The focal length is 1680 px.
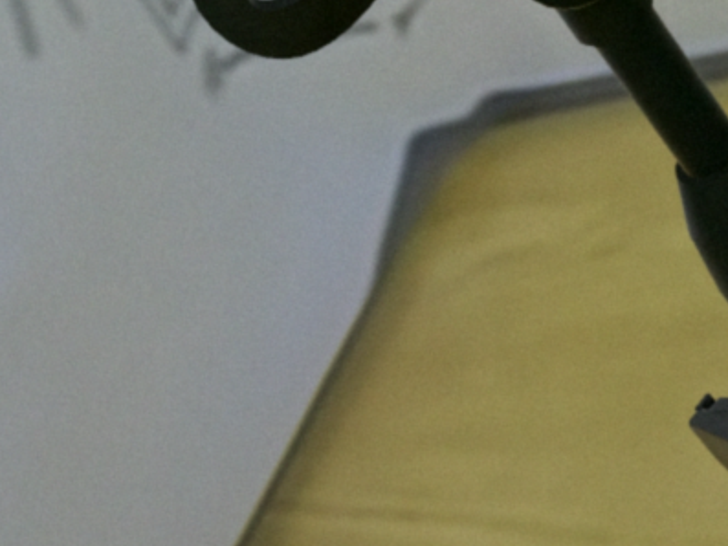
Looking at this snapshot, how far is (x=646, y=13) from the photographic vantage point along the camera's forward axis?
0.242 meters

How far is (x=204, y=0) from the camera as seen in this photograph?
8.66 inches

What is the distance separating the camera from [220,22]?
22.1cm

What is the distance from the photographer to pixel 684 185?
0.858ft

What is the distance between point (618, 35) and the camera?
9.51 inches

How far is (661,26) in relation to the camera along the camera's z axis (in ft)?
0.808
